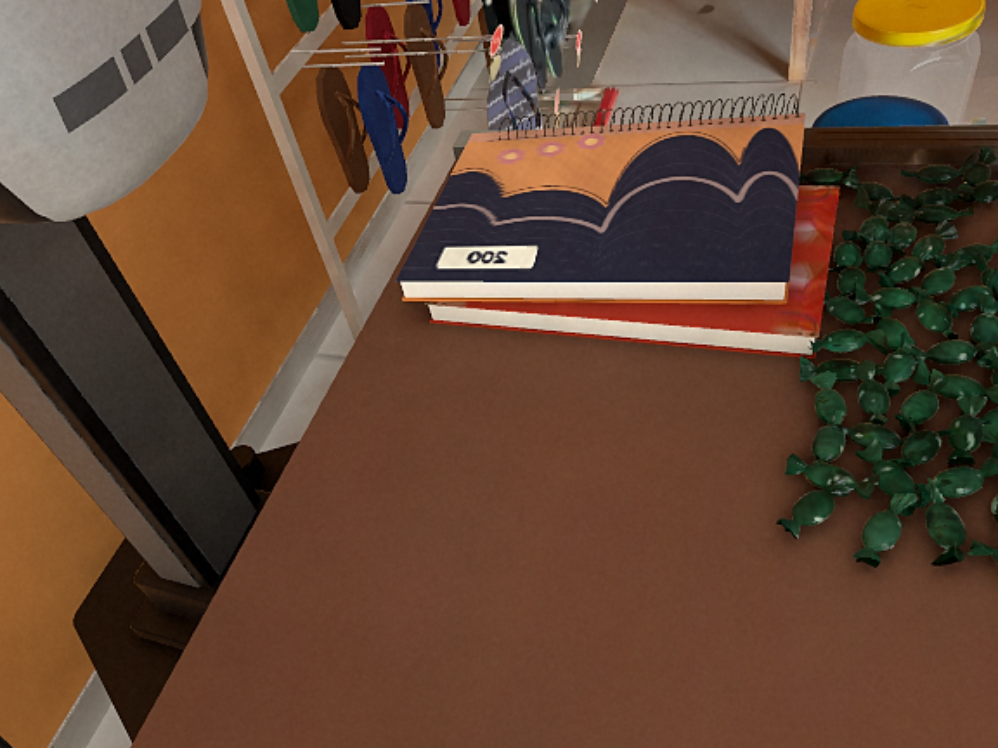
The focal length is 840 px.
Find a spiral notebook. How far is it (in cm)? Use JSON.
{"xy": [548, 215], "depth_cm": 65.3}
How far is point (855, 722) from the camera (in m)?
0.402
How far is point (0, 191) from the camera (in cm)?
53.8
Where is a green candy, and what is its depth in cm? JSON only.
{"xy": [964, 300], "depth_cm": 54.7}
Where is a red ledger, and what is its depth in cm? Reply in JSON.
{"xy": [709, 328], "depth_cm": 56.7}
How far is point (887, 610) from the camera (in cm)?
43.5
